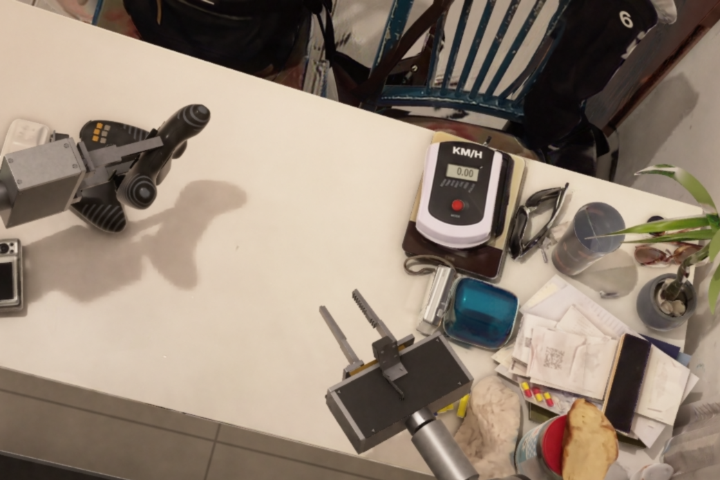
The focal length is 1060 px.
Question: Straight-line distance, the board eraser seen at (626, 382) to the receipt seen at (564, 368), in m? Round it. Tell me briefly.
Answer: Best guess: 0.1m.

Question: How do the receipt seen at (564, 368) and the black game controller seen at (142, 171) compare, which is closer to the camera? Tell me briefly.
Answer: The closer one is the black game controller.

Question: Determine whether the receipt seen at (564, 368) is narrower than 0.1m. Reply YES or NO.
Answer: YES

